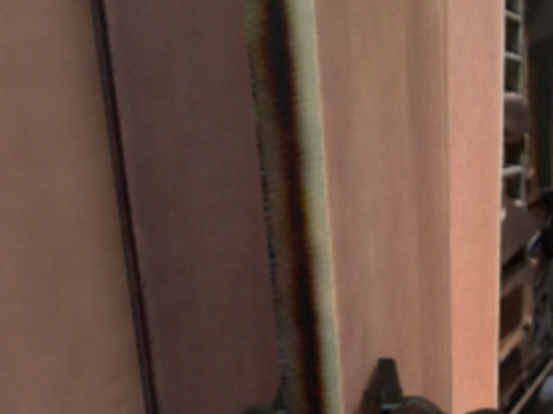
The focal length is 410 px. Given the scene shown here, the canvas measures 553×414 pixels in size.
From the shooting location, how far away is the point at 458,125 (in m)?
0.455

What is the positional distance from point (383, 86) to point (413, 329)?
0.121m

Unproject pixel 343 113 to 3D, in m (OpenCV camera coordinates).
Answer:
(0.021, -0.025, 0.123)

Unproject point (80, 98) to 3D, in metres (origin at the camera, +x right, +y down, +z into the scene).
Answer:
(-0.087, -0.047, 0.226)

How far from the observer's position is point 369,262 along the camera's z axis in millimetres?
139

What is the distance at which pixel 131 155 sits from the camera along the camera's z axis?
0.711 feet

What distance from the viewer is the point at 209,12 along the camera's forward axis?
24.7 centimetres

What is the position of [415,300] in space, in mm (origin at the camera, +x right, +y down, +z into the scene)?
(78, 52, 210)

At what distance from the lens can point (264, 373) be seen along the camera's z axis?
0.256 metres

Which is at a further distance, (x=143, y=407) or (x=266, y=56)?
(x=143, y=407)

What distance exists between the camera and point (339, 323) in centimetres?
11.1

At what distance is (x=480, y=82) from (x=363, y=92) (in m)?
0.424

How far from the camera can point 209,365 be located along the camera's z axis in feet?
0.764

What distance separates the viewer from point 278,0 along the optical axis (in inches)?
4.43

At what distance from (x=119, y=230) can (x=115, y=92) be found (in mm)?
67

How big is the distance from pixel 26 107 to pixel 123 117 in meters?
0.039

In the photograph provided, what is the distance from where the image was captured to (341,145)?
0.394 ft

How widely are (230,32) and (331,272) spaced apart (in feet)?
0.610

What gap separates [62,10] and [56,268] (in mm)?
117
